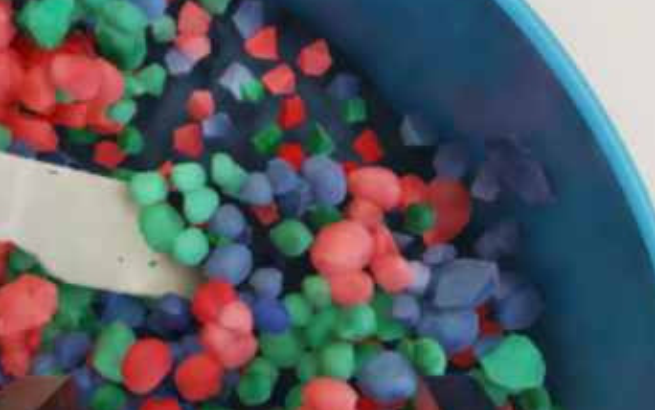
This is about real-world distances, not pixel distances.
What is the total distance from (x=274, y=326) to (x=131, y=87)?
37mm

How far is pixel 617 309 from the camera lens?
0.137m

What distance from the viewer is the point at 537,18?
12.5 cm

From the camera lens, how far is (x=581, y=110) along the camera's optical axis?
0.125 m

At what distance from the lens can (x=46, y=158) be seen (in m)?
0.158

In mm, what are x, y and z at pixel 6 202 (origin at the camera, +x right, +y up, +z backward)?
(-42, 0, -144)

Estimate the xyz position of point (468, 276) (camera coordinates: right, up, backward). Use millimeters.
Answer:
(19, -10, -146)

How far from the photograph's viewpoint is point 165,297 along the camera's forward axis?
154 mm

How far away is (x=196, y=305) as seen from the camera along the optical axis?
149 mm

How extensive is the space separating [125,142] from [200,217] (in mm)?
16

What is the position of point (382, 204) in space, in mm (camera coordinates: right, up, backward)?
(7, 0, -152)

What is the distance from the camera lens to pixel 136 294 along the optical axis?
0.504 ft

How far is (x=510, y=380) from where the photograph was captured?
0.467ft

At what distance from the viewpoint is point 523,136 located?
13.8 centimetres
